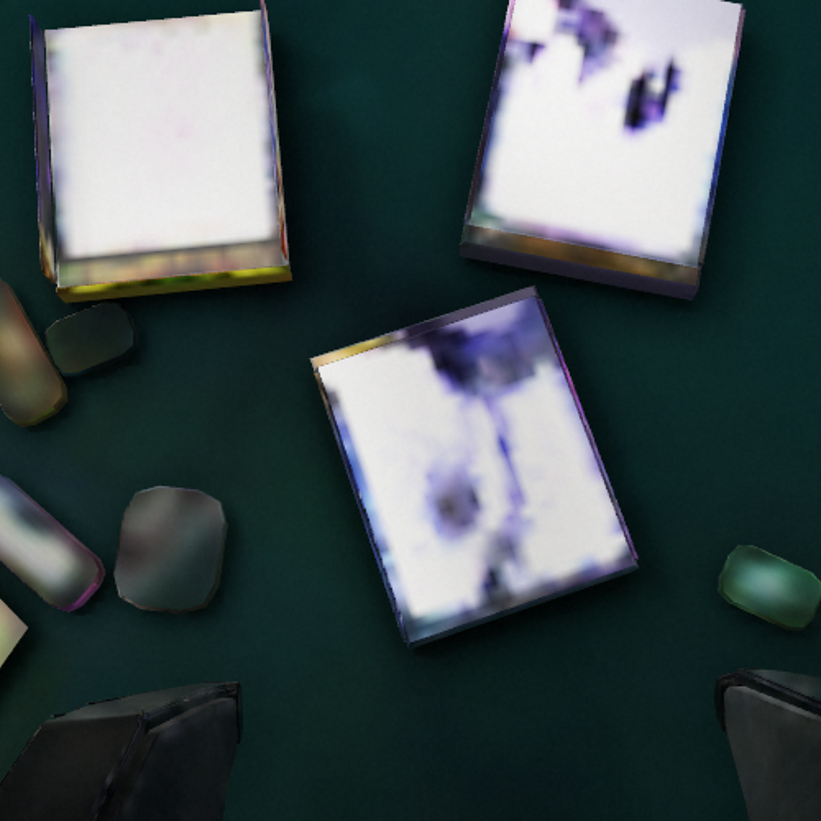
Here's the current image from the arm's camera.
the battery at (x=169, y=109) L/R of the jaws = left
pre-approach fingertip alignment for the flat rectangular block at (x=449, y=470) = 0.1 inches to the left; 0.5 inches up
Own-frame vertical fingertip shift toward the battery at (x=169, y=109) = up
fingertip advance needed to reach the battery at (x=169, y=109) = 2.0 inches
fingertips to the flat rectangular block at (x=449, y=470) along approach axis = 1.2 inches
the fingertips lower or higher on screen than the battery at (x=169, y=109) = lower
